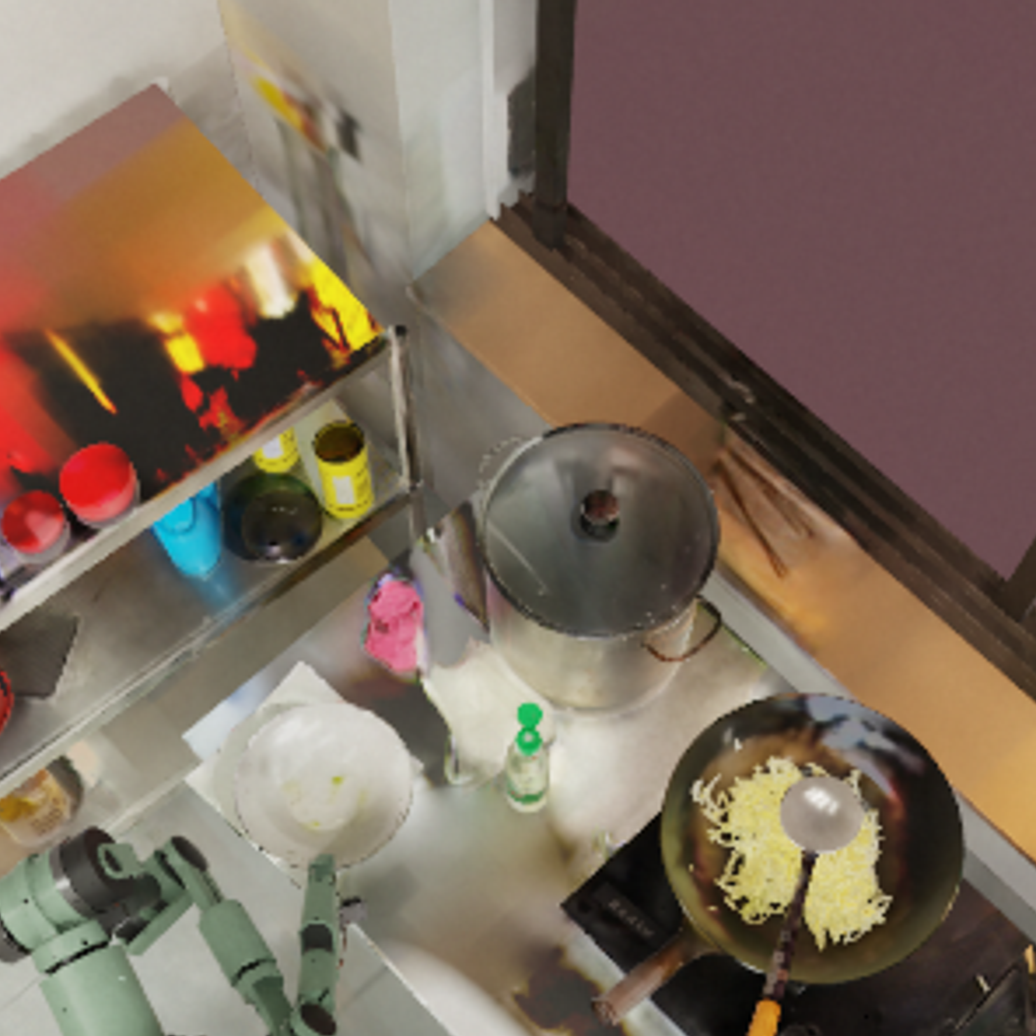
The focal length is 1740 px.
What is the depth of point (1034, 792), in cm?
248.5
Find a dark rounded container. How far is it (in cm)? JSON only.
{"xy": [271, 526], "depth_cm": 282.6}
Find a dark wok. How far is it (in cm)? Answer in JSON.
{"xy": [838, 729], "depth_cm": 224.4}
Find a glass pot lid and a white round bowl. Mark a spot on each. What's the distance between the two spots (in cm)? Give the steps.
Glass pot lid: pixel (547, 537), depth ≈ 224.0 cm
White round bowl: pixel (330, 764), depth ≈ 242.1 cm
Difference across the image ≈ 42.1 cm
Depth difference = 242.1 - 224.0 = 18.1 cm
Total distance = √(difference across the image² + depth difference²) = √(42.1² + 18.1²) = 45.8 cm
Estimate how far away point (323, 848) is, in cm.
235.7
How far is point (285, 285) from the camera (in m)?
2.48
